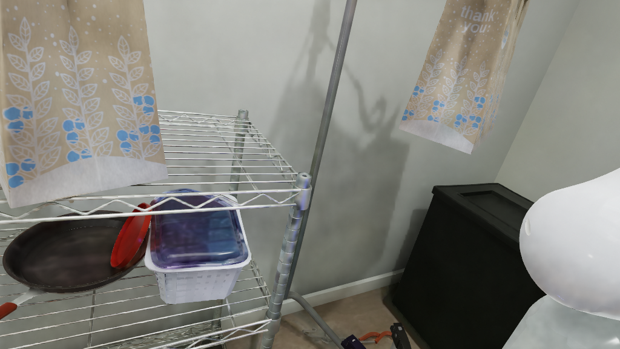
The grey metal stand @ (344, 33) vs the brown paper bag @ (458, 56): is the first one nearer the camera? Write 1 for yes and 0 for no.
0
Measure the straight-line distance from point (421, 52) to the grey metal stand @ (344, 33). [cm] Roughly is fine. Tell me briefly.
50 cm
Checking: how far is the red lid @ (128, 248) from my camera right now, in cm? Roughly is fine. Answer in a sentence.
It's about 68 cm away.
